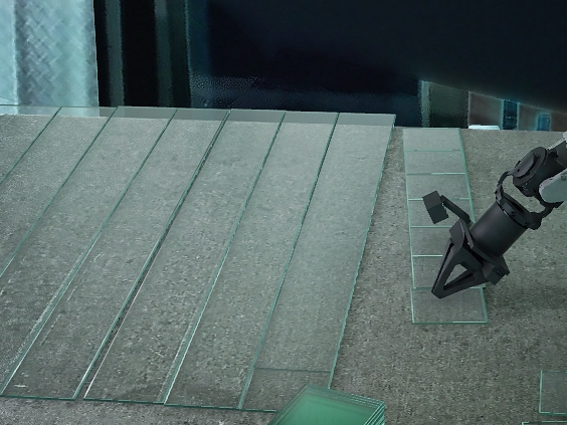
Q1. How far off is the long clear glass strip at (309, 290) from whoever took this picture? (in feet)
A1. 7.1 ft.

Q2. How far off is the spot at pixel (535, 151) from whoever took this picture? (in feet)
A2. 6.8 ft.

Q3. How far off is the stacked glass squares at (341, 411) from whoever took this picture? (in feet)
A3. 5.8 ft.

